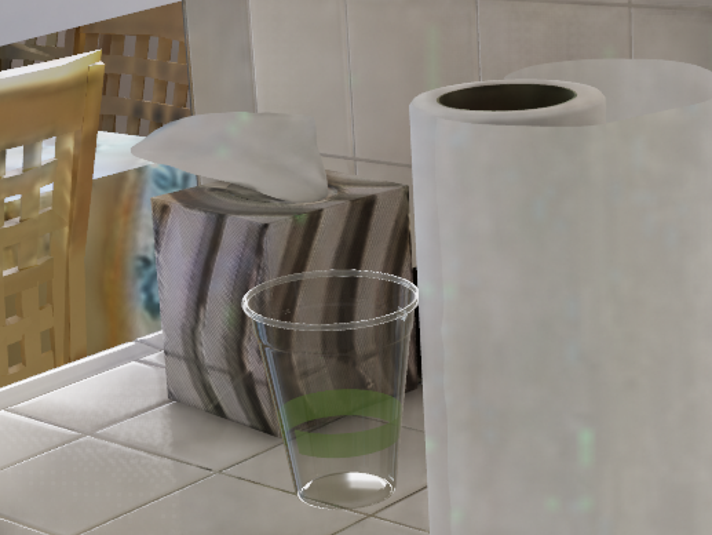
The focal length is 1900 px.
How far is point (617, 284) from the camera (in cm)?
55.5
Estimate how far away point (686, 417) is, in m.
0.584
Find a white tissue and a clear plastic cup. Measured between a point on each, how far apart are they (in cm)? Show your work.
White tissue: pixel (237, 157), depth ≈ 117.1 cm
Clear plastic cup: pixel (354, 353), depth ≈ 95.7 cm
Difference in the image plane ≈ 13.7 cm
Depth difference = 117.1 - 95.7 = 21.4 cm
Total distance = √(difference in the image plane² + depth difference²) = √(13.7² + 21.4²) = 25.4 cm
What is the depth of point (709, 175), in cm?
56.9
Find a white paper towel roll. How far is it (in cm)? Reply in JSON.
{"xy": [570, 160], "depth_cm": 54.0}
